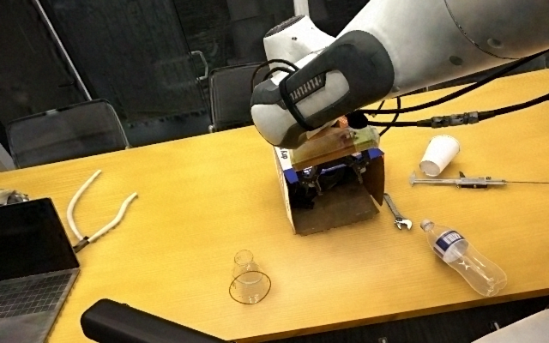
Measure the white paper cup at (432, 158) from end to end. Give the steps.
True span: about 13.1 cm
Edge pixels: (421, 171), (452, 137)
Span in the image = sqrt((452 - 421)^2 + (171 - 137)^2) = 46 px
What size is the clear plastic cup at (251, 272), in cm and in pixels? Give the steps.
True span: about 10.9 cm
Edge pixels: (248, 304), (253, 255)
Span in the image = sqrt((253 - 248)^2 + (304 - 255)^2) = 49 px
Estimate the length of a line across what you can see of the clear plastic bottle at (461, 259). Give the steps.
True span: about 6.1 cm
Edge pixels: (453, 268), (473, 246)
Span in the image = sqrt((473 - 453)^2 + (268 - 246)^2) = 30 px
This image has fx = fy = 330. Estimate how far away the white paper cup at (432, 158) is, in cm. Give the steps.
Depth = focal length * true span / span in the image = 330 * 13.1 / 46 = 94.0 cm
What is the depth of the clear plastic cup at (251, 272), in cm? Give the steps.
Depth = focal length * true span / span in the image = 330 * 10.9 / 49 = 73.4 cm
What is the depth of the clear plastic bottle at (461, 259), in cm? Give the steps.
Depth = focal length * true span / span in the image = 330 * 6.1 / 30 = 67.1 cm
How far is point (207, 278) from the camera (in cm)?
81.8
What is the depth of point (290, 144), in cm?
42.9
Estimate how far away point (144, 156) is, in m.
1.369
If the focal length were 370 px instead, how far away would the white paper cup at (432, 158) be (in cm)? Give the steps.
Depth = focal length * true span / span in the image = 370 * 13.1 / 46 = 105.4 cm
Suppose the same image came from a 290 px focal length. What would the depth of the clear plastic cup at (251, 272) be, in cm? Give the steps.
Depth = focal length * true span / span in the image = 290 * 10.9 / 49 = 64.5 cm
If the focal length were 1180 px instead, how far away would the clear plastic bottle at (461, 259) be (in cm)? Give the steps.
Depth = focal length * true span / span in the image = 1180 * 6.1 / 30 = 239.9 cm
